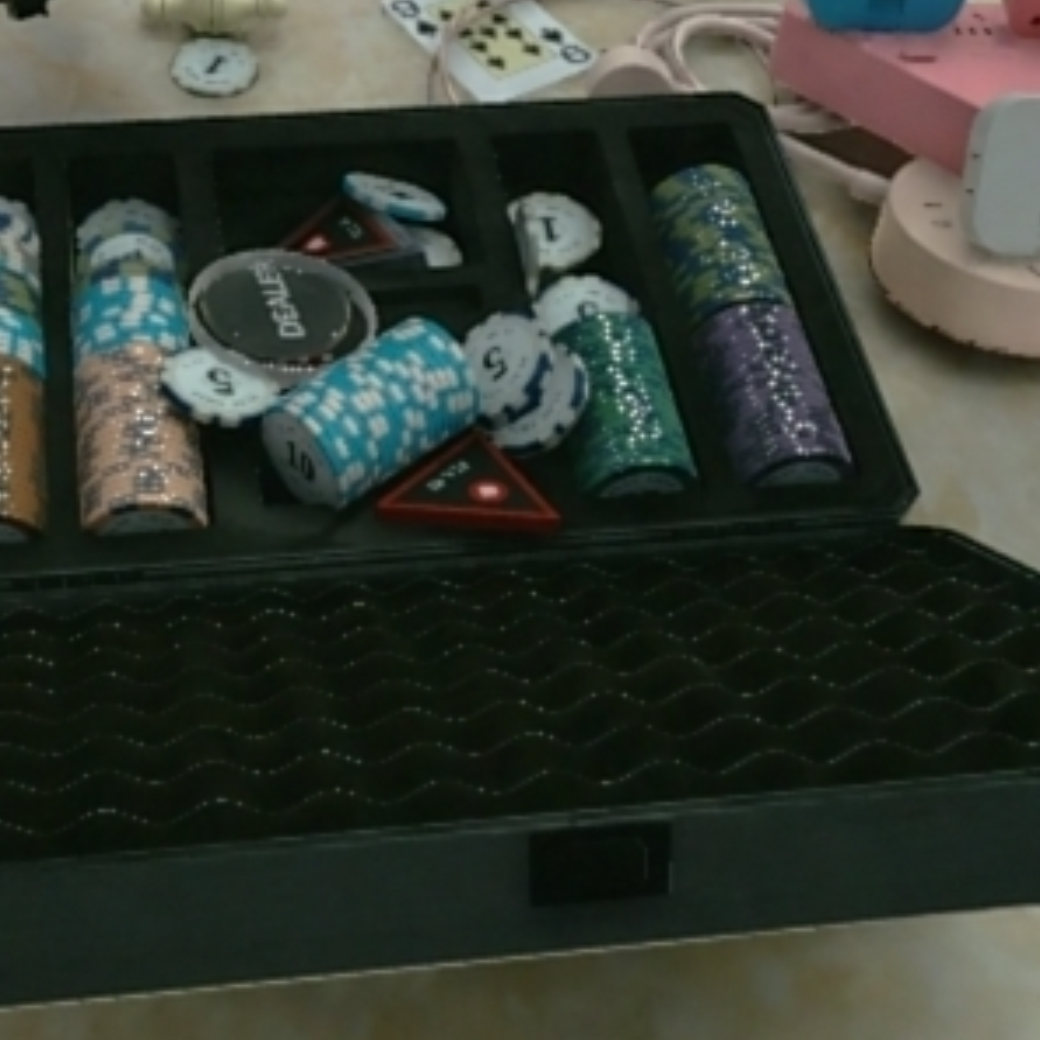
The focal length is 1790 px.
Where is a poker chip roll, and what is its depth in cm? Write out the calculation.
Location: (733, 264)
Opposite edges: (669, 263), (766, 231)
Span in pixels = sqrt((766 - 669)**2 + (263 - 231)**2) = 102 px
Actual span ~ 3.7 cm
Distance from the camera = focal length * actual span / span in pixels = 1790 * 3.7 / 102 = 64.9 cm
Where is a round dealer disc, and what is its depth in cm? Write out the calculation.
Location: (323, 323)
Opposite edges: (189, 316), (373, 316)
Span in pixels = 373 - 189 = 184 px
Actual span ~ 6.2 cm
Distance from the camera = focal length * actual span / span in pixels = 1790 * 6.2 / 184 = 60.3 cm
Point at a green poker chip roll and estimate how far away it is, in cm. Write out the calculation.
Location: (635, 453)
Opposite edges: (578, 417), (671, 394)
Span in pixels = sqrt((671 - 578)**2 + (417 - 394)**2) = 96 px
Actual span ~ 3.2 cm
Distance from the camera = focal length * actual span / span in pixels = 1790 * 3.2 / 96 = 59.7 cm
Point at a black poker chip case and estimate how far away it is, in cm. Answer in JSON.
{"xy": [712, 789], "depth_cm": 37.9}
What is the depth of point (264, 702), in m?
0.445
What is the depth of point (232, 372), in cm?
58.1
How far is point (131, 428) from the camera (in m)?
0.560
